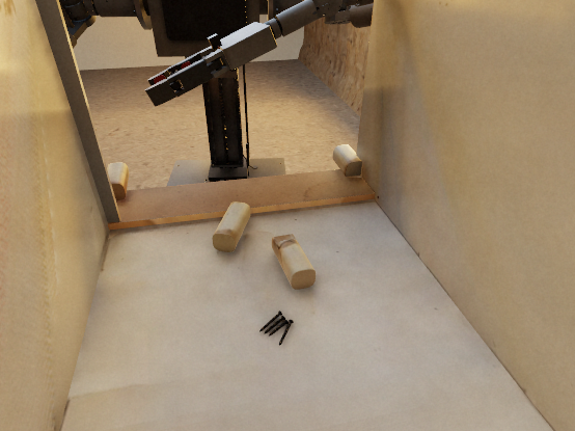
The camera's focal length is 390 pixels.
* **lens-to-upright board seen at column 80, row 108 distance (cm):** 71
* **lens-to-brown rail seen at column 192, row 197 distance (cm):** 94
* **pixel column 189, row 203 depth (from camera) (cm):** 92
* **nearer item, pixel column 359, row 416 vs pixel column 299, row 318:** pixel column 359, row 416
* **farther from viewpoint pixel column 421, row 265 vs pixel column 49, row 199:** pixel column 421, row 265
* **pixel column 26, row 252 camera range (cm):** 47
